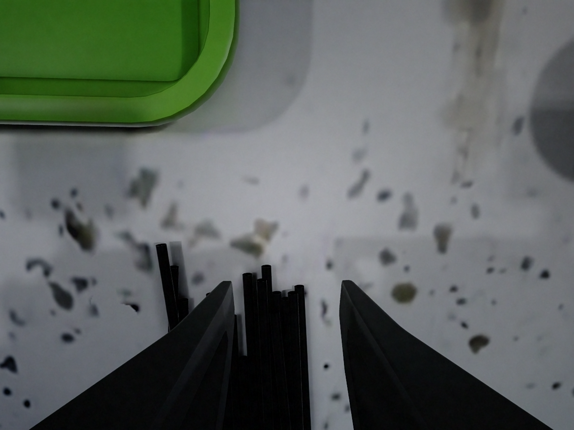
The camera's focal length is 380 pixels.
### How far would the fingers have to move in a straight line to touch the black straw at 174,317? Reply in plain English.
About 8.2 centimeters straight-line.

### Going by the picture from the wrist, should the gripper shift up or shift down to point at the spot at 79,45? Reply in plain English.
The gripper should go up.

### Determine whether the gripper is lined up with the spot at 136,87 to a tolerance of 4 centimeters.
No

